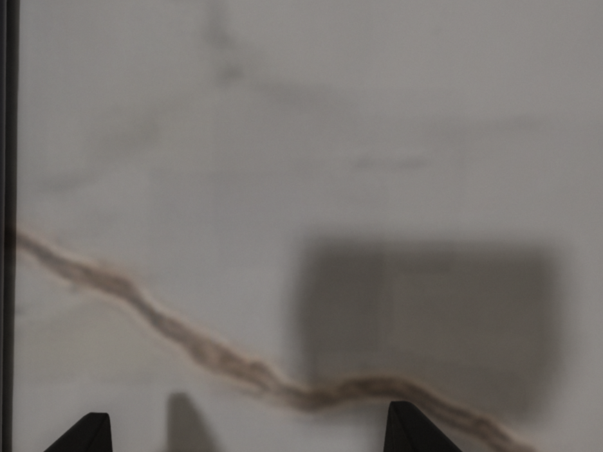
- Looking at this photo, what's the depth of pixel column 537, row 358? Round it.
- 15 cm.
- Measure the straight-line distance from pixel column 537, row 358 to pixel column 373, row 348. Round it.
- 3 cm.
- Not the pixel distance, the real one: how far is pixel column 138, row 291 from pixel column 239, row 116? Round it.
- 4 cm.
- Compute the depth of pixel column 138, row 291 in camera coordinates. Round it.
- 14 cm.
